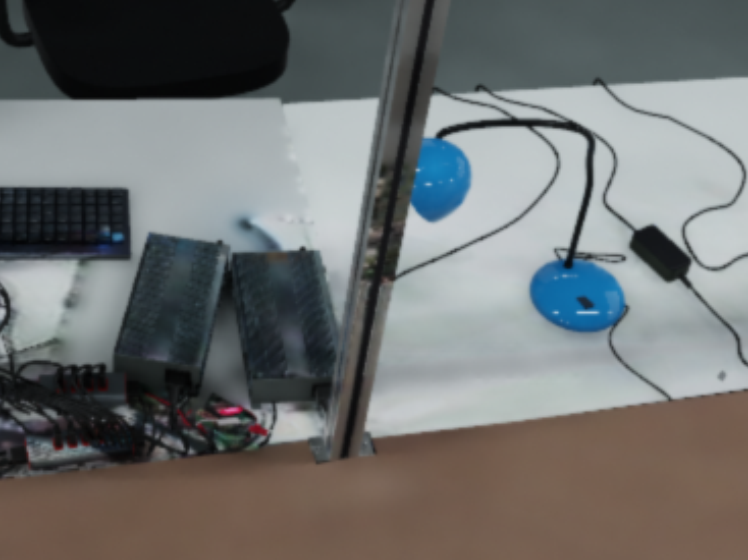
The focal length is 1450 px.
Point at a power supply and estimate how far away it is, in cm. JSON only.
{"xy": [270, 282], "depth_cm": 199.8}
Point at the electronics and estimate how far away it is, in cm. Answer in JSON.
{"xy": [231, 412], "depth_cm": 187.6}
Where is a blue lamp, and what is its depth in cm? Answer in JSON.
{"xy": [600, 304], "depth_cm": 211.5}
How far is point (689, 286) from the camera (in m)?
2.190
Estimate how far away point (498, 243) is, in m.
2.206
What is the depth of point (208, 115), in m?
2.282
